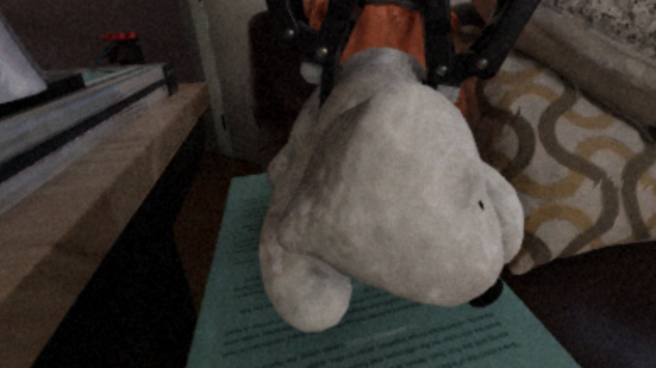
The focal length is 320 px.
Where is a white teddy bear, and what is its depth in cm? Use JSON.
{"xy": [341, 195], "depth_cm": 9.9}
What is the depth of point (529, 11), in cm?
14.4
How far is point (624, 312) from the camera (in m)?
0.364
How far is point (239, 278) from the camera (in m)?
0.186
